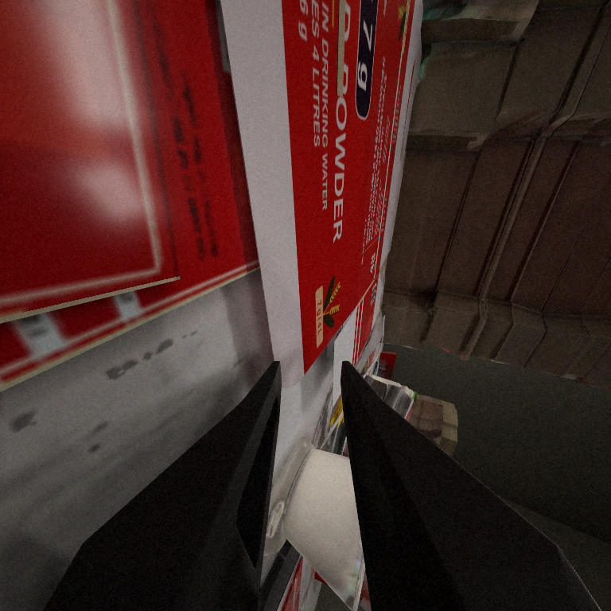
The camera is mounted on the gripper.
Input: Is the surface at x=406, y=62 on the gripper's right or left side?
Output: Right
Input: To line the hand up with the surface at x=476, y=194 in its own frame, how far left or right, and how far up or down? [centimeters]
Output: 23.8 centimeters to the right; 5.1 centimeters up
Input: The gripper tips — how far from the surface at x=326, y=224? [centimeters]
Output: About 7.3 centimeters
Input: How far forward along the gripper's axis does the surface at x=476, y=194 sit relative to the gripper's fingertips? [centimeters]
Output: About 28.7 centimeters
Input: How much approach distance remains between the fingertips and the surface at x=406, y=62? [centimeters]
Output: About 17.7 centimeters
